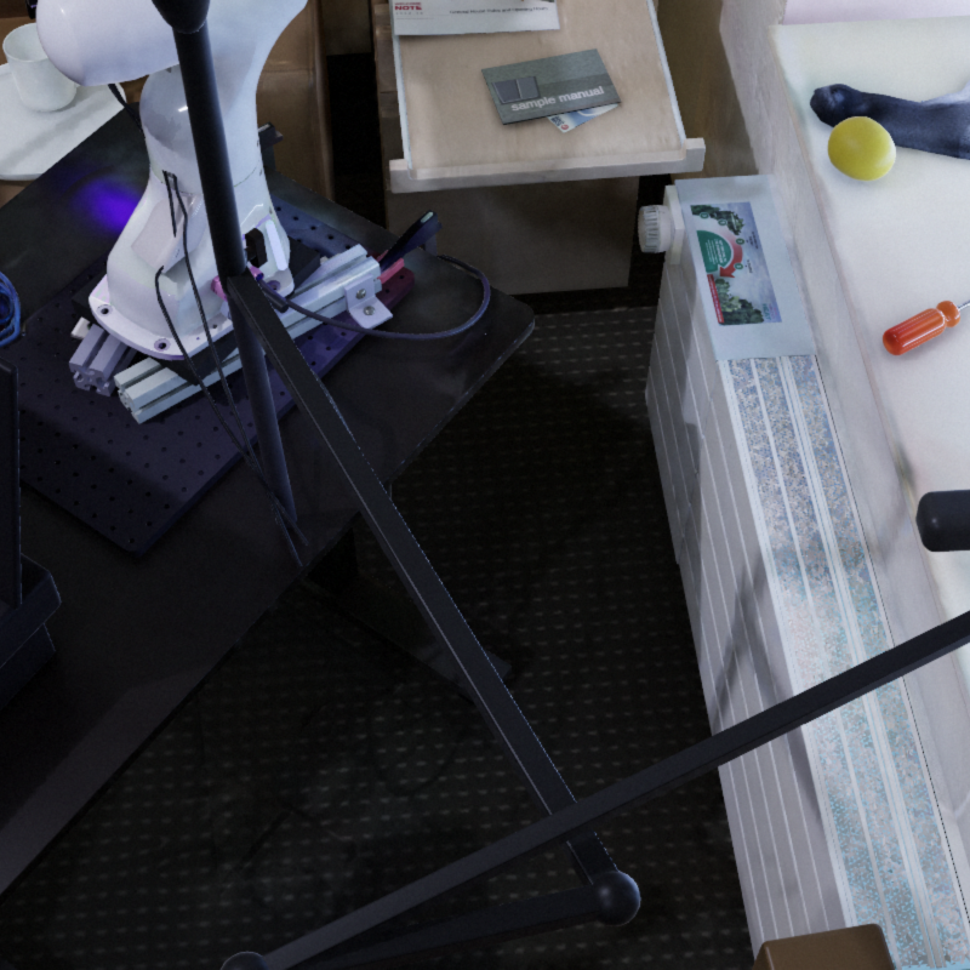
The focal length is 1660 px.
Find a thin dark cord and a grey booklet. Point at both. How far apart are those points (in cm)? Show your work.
Thin dark cord: pixel (349, 326), depth: about 172.1 cm
Grey booklet: pixel (558, 87), depth: about 208.4 cm
Gap across the image: about 40.9 cm
Depth gap = 208.4 - 172.1 = 36.3 cm
Straight-line distance = sqrt(gap across the image^2 + depth gap^2) = sqrt(40.9^2 + 36.3^2) = 54.7 cm
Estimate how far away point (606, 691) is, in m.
2.372
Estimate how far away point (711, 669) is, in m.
2.118
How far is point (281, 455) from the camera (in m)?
1.558
